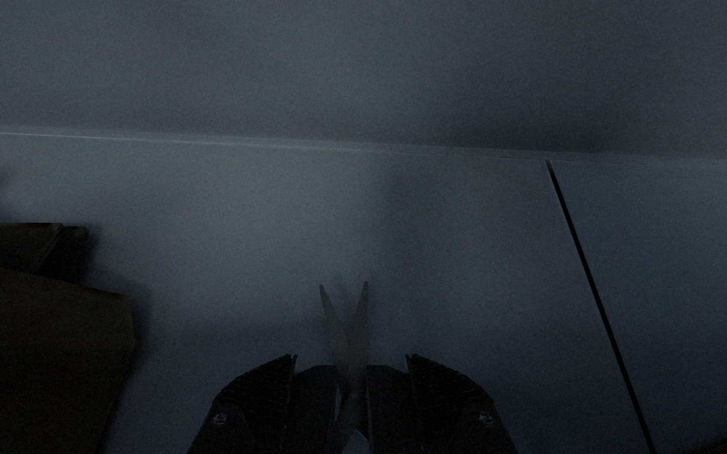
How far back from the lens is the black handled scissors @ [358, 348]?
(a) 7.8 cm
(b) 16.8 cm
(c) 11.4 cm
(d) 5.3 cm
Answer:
(b) 16.8 cm
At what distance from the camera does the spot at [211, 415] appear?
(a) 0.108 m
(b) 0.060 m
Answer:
(a) 0.108 m
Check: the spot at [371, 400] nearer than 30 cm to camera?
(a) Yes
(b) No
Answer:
(a) Yes
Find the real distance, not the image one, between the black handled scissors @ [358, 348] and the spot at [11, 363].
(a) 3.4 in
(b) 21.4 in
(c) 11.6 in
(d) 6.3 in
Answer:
(d) 6.3 in
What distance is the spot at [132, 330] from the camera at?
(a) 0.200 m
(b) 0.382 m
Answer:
(a) 0.200 m
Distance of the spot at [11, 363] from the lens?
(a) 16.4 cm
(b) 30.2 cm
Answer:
(a) 16.4 cm
